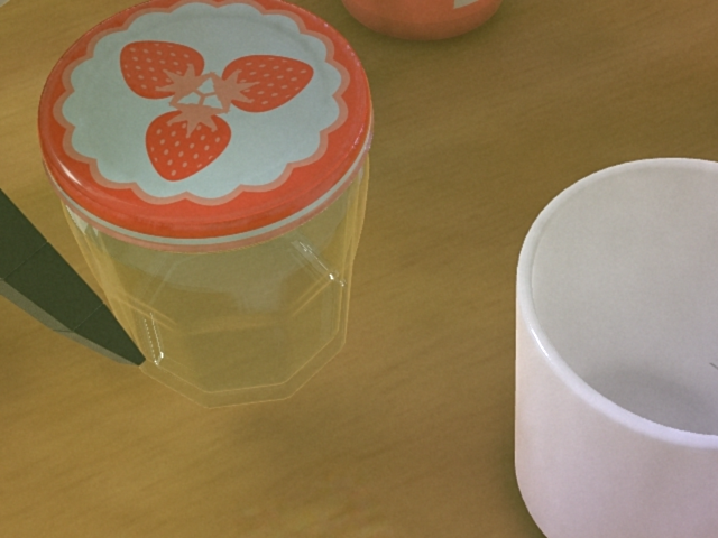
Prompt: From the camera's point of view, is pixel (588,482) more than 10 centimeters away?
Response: yes

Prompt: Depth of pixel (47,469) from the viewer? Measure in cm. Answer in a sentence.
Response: Measured from the camera, pixel (47,469) is 33.1 centimeters away.

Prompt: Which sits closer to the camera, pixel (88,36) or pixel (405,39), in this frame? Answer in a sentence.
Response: Between pixel (88,36) and pixel (405,39), the one that comes first in depth is pixel (88,36).

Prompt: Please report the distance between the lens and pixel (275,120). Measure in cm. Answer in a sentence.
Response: Along the camera's viewing axis, pixel (275,120) is 27.1 centimeters out.

